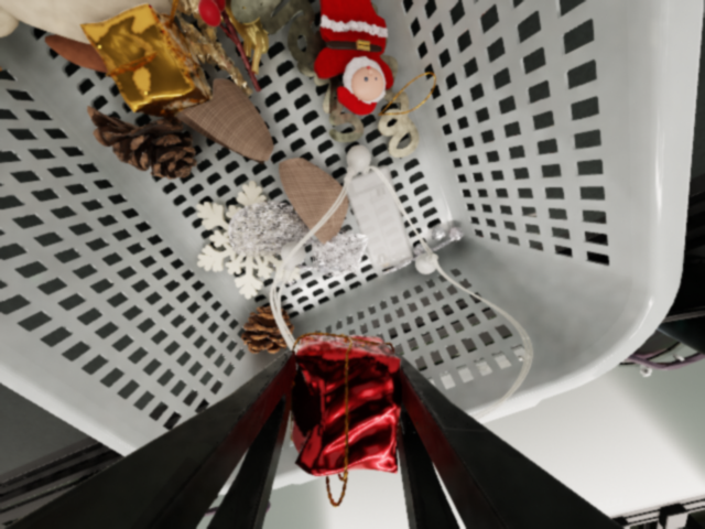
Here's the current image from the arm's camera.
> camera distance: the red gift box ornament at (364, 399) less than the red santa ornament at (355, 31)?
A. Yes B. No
A
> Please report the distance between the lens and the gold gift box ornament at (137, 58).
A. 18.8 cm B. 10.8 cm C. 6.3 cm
B
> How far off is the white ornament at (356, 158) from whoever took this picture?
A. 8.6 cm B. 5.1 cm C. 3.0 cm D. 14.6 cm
D
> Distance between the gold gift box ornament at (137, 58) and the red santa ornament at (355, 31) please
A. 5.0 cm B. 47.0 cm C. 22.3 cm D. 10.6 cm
D
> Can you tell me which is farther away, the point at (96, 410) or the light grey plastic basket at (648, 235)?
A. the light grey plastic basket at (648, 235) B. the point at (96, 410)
B
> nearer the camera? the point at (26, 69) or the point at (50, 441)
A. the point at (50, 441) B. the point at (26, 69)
B
